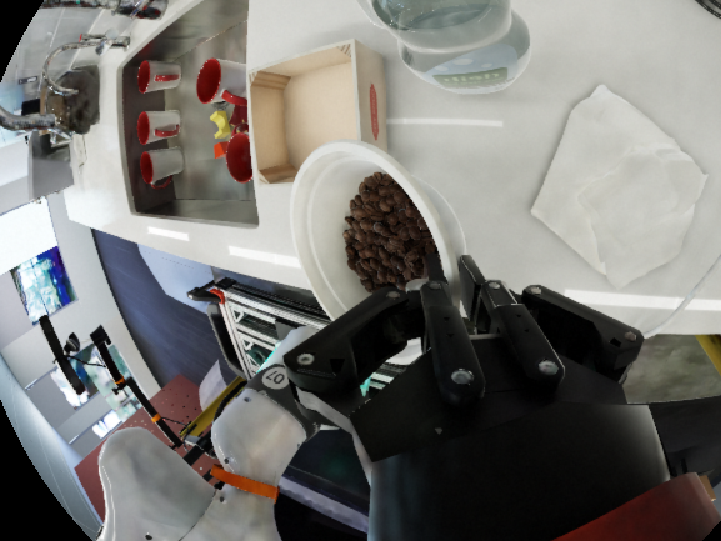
fingertips—the white napkins at (604, 194) distance (centimeters)?
19.4
